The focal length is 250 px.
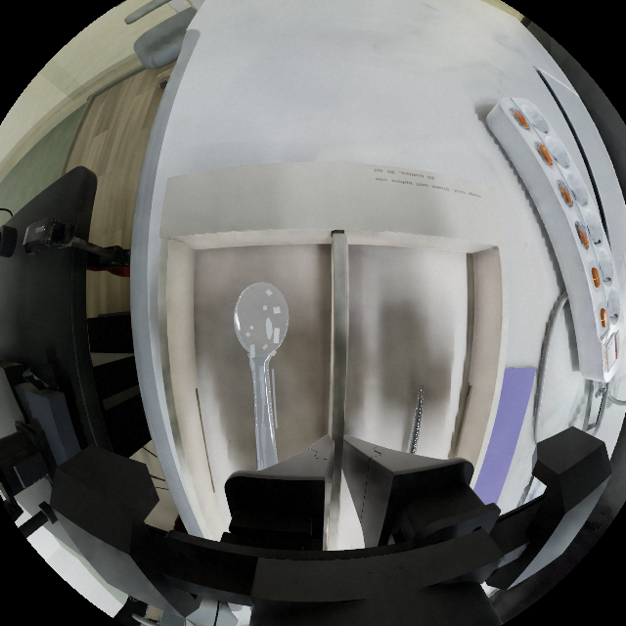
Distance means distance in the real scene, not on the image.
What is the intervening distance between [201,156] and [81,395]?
25.6 cm

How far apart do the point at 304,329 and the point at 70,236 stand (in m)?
0.223

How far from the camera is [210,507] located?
125 millimetres

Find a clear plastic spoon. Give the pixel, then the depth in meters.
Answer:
(267,314), 0.130 meters

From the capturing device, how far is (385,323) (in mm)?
133

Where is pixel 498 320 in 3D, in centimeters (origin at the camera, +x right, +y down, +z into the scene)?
(10.0, 0.4, 11.0)

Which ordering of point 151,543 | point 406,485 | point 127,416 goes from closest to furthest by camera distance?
point 151,543, point 406,485, point 127,416

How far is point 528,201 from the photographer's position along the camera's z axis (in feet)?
0.551

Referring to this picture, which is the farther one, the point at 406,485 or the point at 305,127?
the point at 305,127

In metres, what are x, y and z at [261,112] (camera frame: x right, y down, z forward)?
(-0.046, -0.179, 0.172)

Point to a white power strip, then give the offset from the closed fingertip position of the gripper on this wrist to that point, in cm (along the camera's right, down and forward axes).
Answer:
(598,318), offset (25.8, -6.6, -0.1)

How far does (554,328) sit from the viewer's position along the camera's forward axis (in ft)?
0.535

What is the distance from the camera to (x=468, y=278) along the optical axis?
0.132 metres

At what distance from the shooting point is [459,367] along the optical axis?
0.134 metres

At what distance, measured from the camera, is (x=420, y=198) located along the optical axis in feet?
0.344

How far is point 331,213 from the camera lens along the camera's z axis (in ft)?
0.345

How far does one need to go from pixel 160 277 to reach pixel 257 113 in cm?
17.5

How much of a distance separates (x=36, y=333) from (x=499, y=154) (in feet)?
1.795

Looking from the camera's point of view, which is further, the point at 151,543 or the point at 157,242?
the point at 157,242
